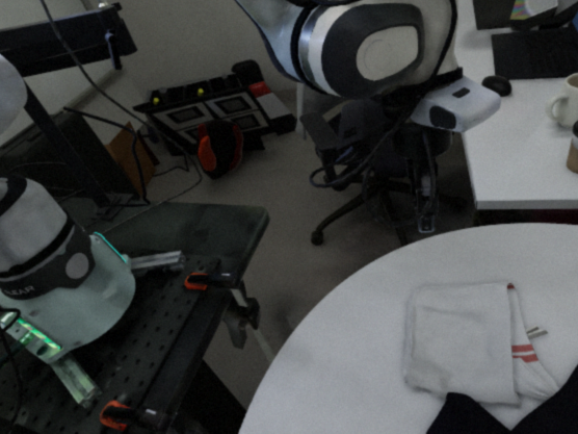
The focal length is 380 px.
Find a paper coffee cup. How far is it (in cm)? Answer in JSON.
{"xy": [576, 161], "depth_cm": 76.2}
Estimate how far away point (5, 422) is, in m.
0.54
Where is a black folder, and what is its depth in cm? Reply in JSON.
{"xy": [522, 18], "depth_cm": 127.8}
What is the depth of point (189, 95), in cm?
228.2
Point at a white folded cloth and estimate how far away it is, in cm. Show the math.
Location: (462, 340)
Opposite edges: (481, 285), (481, 401)
Size in pixels = 401 - 285 = 116 px
Physical size ≈ 17.8 cm
Distance = focal length · physical size / size in pixels = 380 · 17.8 / 116 = 58.3 cm
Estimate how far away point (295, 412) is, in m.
0.56
